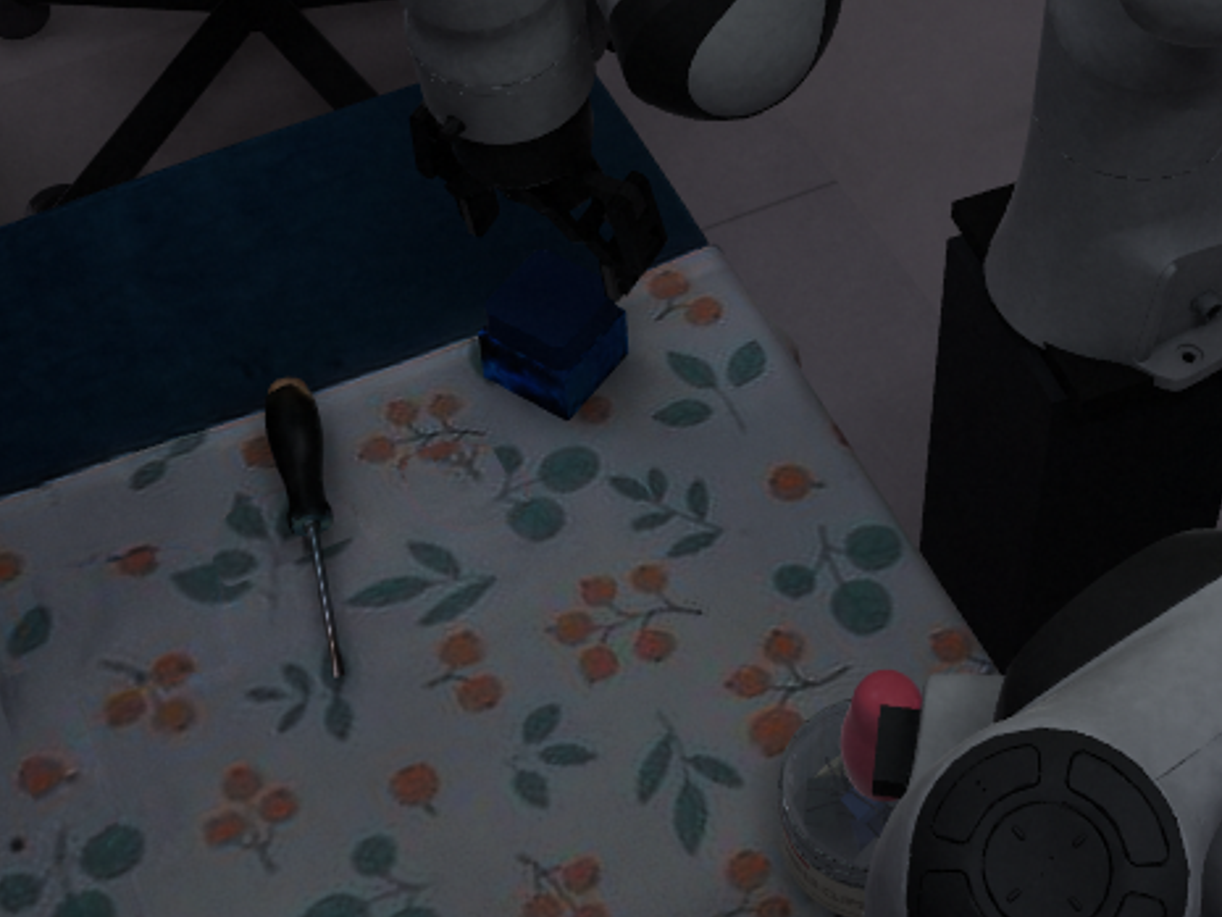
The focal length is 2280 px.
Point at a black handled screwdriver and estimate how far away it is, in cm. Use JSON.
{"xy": [303, 495], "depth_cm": 126.0}
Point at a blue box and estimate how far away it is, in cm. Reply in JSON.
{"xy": [550, 348], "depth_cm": 128.4}
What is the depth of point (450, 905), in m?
1.12
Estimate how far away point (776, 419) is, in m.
1.32
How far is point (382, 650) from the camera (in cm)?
121.8
